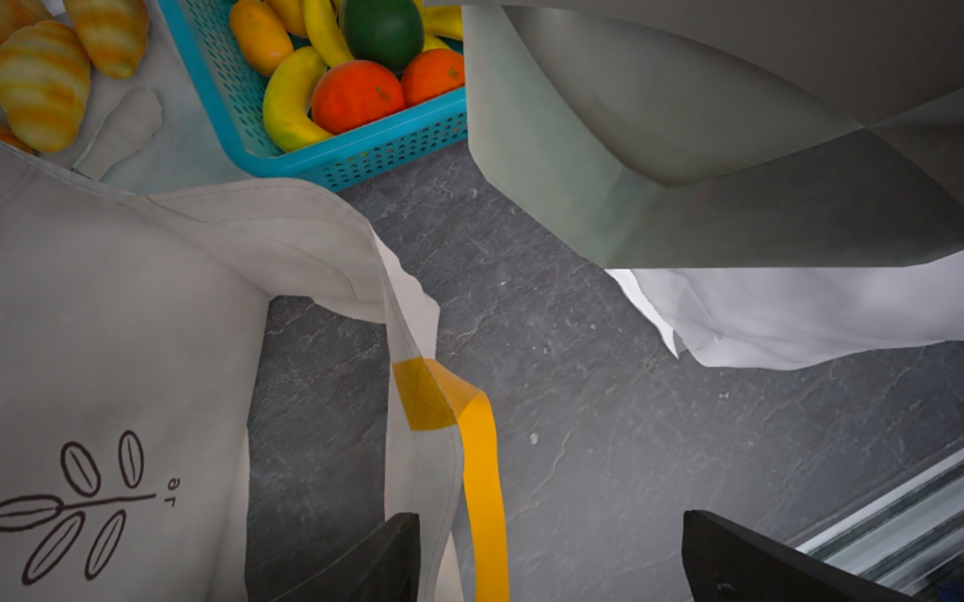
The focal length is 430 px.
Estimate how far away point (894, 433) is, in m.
0.360
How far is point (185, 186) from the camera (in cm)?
37.8
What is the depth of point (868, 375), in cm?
37.2
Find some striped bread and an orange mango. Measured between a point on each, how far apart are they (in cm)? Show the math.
Striped bread: pixel (52, 92), depth ≈ 35.5 cm
Orange mango: pixel (256, 40), depth ≈ 36.9 cm
Offset in the image plane ≈ 17.0 cm
Depth offset = 36.9 - 35.5 = 1.4 cm
Straight-line distance = √(offset in the image plane² + depth offset²) = √(17.0² + 1.4²) = 17.1 cm
